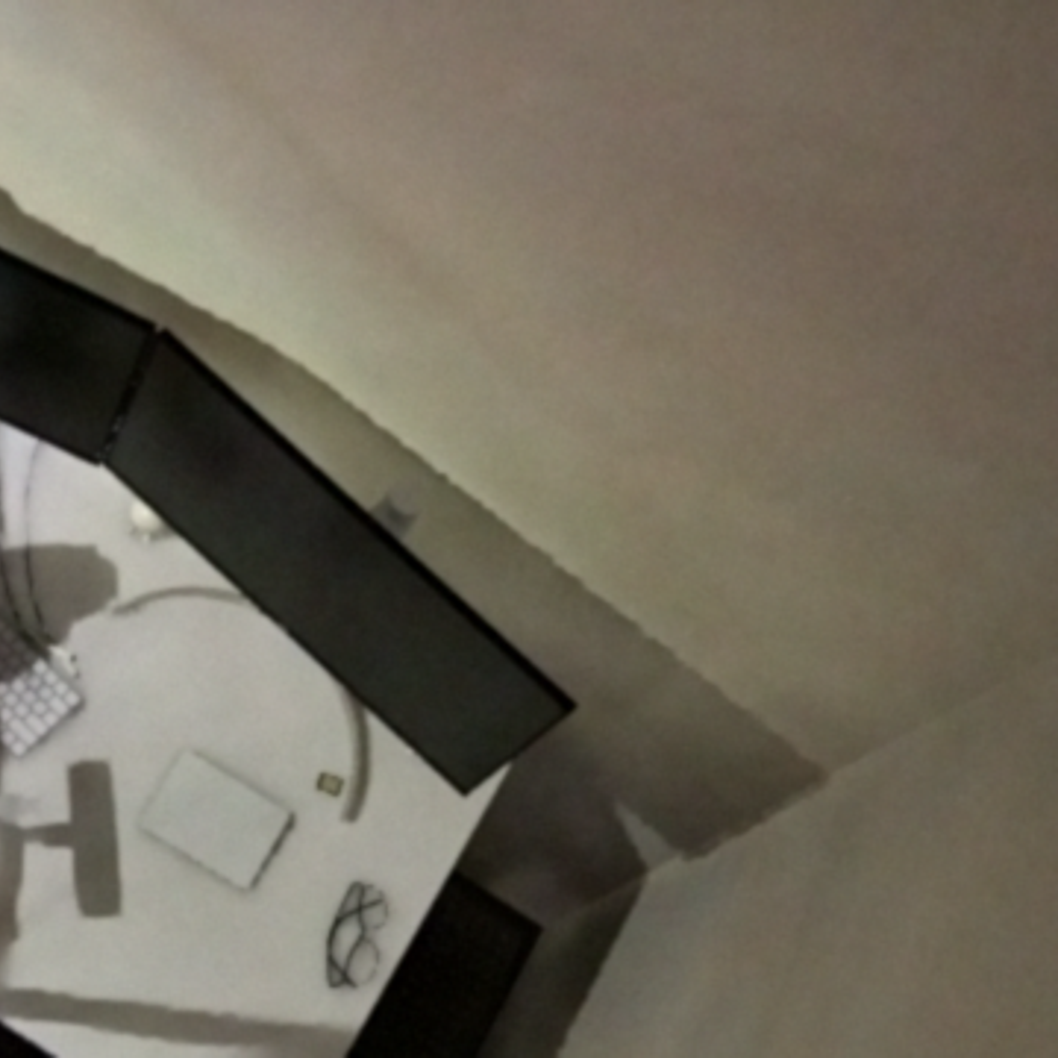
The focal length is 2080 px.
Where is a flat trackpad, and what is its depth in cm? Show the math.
Position in the image: (218, 806)
Edge pixels: (162, 787), (267, 852)
Size in pixels = sqrt((267 - 162)**2 + (852 - 787)**2) = 123 px
Real size ~ 15.8 cm
Depth = focal length * real size / size in pixels = 2080 * 15.8 / 123 = 267.2 cm
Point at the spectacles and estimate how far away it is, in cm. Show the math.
Position in the image: (360, 968)
Edge pixels: (346, 981), (365, 884)
Size in pixels = sqrt((365 - 346)**2 + (981 - 884)**2) = 99 px
Real size ~ 12.6 cm
Depth = focal length * real size / size in pixels = 2080 * 12.6 / 99 = 264.7 cm
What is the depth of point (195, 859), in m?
2.65
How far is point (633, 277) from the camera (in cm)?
202.9
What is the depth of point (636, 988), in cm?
287.3
